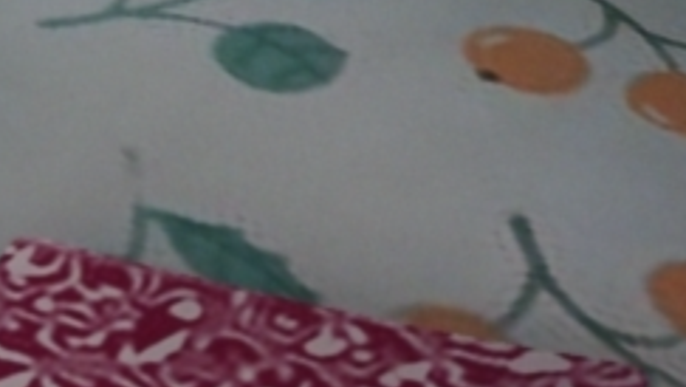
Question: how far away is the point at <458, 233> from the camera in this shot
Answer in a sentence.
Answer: The point at <458, 233> appears at a camera distance of 0.326 metres.

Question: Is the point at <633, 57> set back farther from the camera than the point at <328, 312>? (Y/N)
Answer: Y.

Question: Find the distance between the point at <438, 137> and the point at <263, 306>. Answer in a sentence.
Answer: Between the point at <438, 137> and the point at <263, 306>, the distance is 0.065 metres.

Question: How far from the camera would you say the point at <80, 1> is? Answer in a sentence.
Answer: The point at <80, 1> is at a depth of 0.370 metres.

